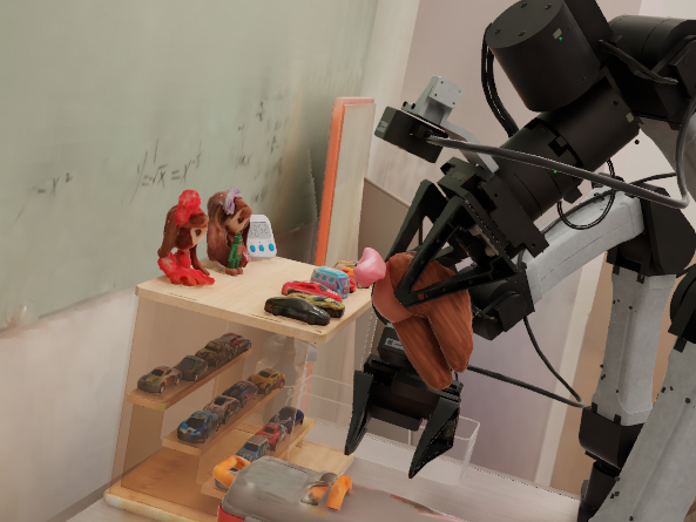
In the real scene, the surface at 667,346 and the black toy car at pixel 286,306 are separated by 1.6 m, point to point.
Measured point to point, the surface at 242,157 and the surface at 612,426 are 0.8 m apart.
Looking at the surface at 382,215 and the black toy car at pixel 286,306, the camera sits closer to the black toy car at pixel 286,306.
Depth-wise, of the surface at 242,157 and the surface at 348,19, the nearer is the surface at 242,157.
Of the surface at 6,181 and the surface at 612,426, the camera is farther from the surface at 612,426.
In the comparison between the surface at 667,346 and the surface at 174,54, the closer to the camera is the surface at 174,54.
